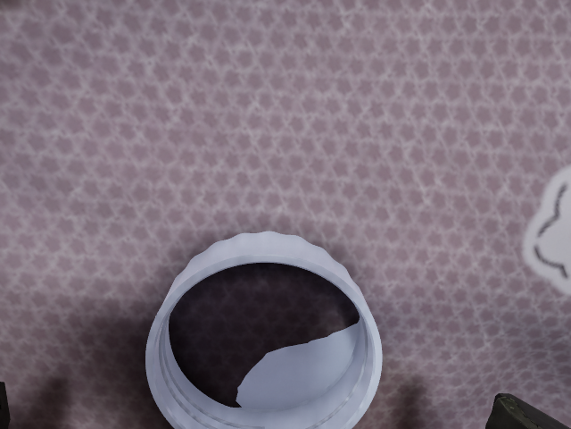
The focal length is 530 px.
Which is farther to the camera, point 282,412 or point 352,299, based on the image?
point 282,412

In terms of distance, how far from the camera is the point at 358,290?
0.385 feet

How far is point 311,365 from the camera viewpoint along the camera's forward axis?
0.428ft

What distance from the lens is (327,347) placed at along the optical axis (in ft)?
0.424

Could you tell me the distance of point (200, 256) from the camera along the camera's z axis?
0.119 meters

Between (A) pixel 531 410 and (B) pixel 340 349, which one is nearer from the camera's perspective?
(A) pixel 531 410

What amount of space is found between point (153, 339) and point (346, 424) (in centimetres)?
4.6

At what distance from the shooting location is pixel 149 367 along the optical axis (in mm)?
111

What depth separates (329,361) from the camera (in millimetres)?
130

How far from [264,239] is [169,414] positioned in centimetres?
4.3

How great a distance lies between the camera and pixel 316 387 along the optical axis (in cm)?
13.2

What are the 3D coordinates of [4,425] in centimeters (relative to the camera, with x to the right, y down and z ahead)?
(-5.0, 3.7, 9.4)

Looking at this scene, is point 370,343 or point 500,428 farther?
point 370,343

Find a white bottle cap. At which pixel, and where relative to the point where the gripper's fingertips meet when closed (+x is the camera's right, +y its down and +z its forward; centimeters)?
(335,386), offset (1.9, 0.6, 3.6)

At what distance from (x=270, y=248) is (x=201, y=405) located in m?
0.046

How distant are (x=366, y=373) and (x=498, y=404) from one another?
33 millimetres

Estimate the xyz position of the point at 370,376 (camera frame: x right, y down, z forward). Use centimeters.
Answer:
(1.8, 3.5, 11.4)

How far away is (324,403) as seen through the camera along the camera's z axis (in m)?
0.129
